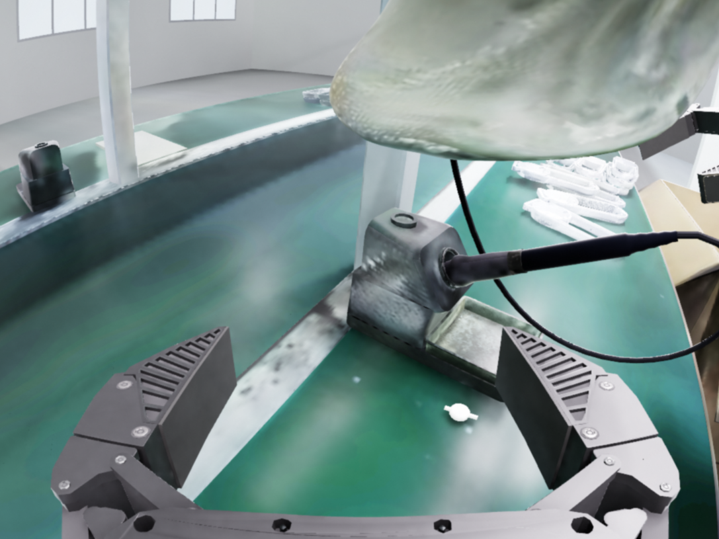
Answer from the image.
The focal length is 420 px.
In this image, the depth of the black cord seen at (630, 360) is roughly 11.7 inches.
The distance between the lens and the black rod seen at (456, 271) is 11.8 inches.
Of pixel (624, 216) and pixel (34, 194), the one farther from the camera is pixel (624, 216).
